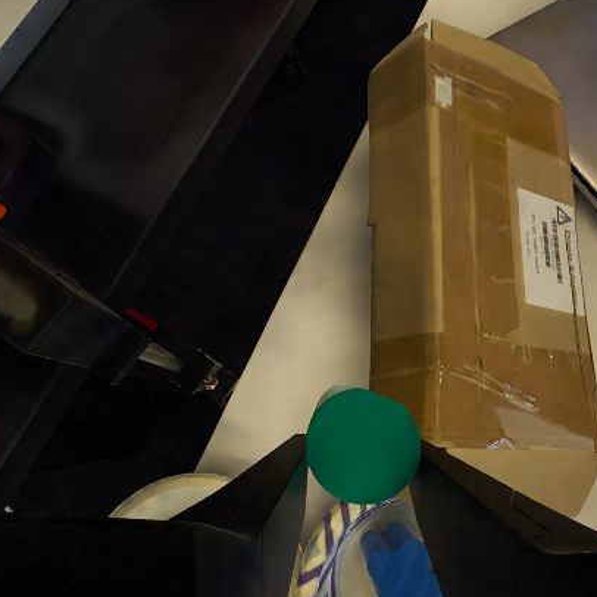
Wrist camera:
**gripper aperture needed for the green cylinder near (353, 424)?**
Roughly 0.029 meters

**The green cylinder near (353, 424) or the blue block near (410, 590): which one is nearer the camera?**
The green cylinder

